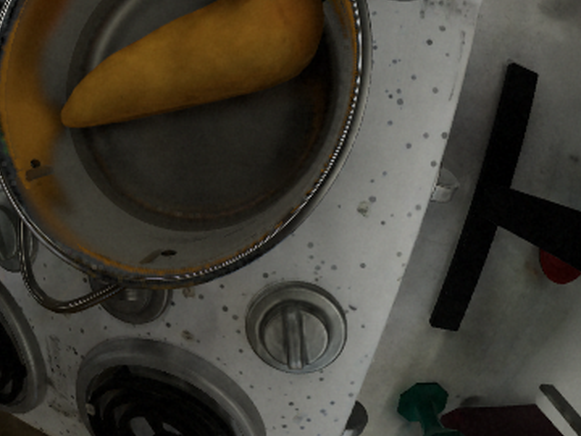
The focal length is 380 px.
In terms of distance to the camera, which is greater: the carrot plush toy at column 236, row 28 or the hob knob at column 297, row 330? the hob knob
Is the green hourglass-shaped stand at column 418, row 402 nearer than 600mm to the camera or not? nope
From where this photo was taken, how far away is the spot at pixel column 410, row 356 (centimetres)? ~81.2cm
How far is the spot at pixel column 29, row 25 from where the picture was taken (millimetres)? ~103mm
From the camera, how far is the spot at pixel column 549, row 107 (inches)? ~26.1in
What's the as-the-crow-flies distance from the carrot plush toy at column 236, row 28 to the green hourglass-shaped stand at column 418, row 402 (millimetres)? ~933mm
